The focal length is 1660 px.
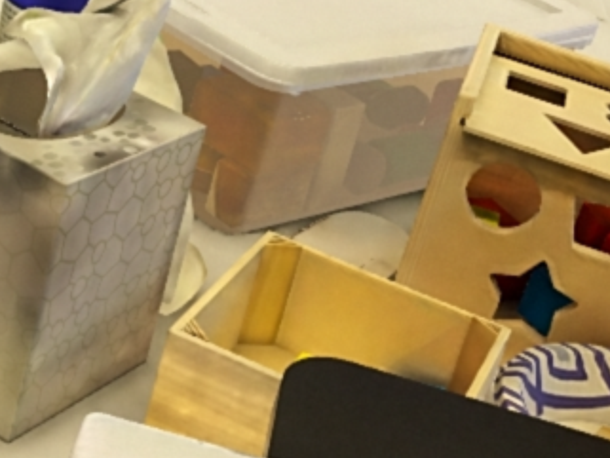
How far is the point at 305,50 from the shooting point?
3.014 ft

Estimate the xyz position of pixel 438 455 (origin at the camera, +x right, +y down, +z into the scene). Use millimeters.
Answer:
(42, 72, 537)

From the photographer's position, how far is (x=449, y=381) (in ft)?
2.75

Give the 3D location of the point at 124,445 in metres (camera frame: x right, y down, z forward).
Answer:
(-0.052, 0.062, 0.477)

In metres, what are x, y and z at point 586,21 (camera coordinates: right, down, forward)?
(0.188, -0.139, 1.116)

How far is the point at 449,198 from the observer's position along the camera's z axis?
883 mm

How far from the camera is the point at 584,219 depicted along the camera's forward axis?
3.185 ft

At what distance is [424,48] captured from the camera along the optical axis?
97.7 centimetres

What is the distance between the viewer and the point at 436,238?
2.929 ft

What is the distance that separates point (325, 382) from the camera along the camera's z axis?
21.89 inches

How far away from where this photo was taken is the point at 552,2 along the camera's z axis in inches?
44.69

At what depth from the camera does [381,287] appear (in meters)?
0.83

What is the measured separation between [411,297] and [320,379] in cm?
27.5
